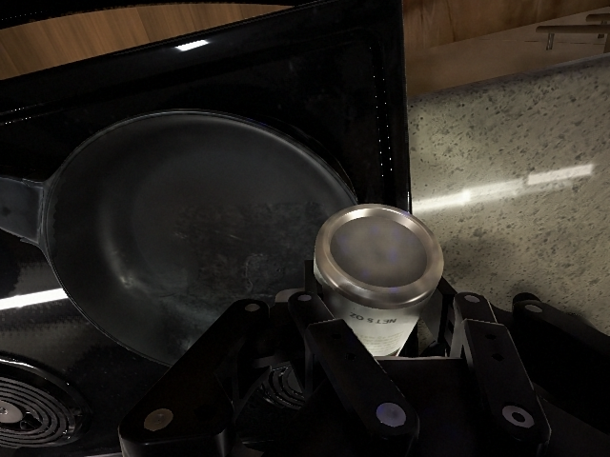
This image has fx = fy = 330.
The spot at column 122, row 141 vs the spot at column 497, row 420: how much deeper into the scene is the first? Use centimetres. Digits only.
17.6
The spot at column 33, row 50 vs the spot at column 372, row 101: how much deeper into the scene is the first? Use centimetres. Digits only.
77.2
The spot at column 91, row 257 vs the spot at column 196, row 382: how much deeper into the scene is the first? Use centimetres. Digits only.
21.9
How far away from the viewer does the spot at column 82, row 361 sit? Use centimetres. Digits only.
43.3
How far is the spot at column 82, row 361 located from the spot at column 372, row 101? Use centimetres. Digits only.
47.7
